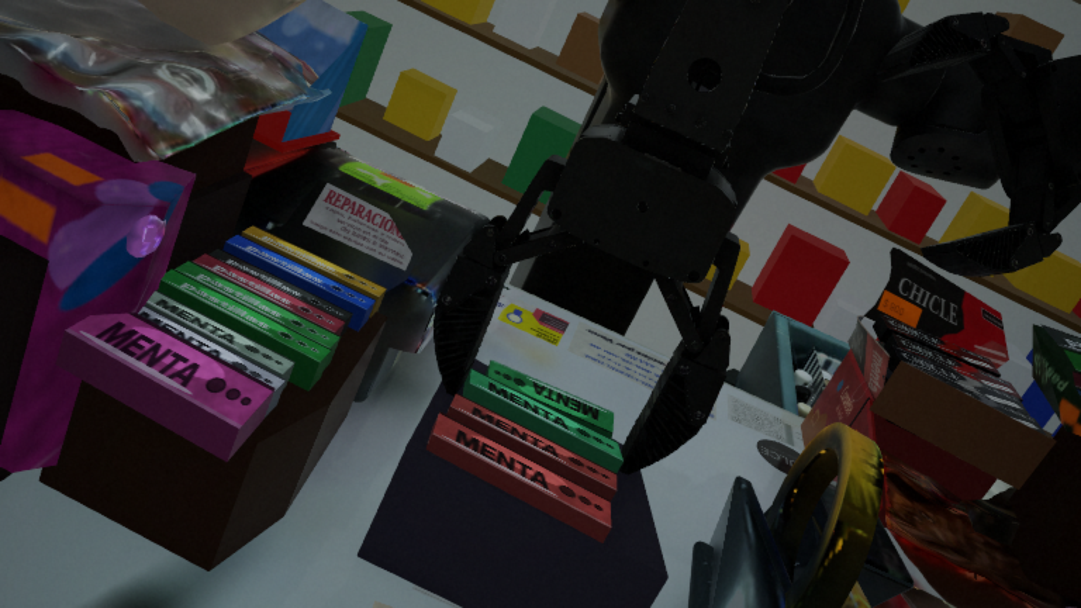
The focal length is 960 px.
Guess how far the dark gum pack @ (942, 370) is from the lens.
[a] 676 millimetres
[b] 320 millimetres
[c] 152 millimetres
[a] 676 millimetres
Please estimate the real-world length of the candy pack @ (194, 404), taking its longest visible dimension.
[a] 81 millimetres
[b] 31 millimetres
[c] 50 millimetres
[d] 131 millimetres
[a] 81 millimetres
